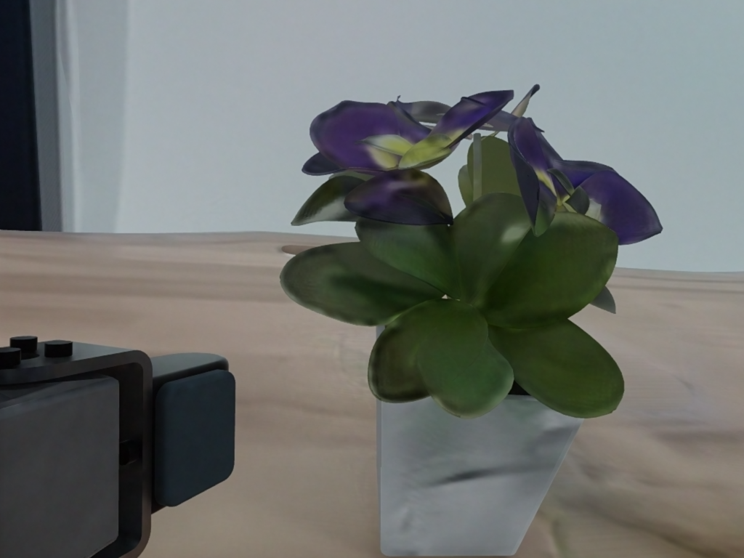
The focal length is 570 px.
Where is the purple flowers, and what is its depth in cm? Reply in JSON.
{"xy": [546, 251], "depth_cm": 14.5}
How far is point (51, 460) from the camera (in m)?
0.079
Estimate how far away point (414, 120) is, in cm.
17.9
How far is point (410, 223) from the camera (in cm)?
13.9
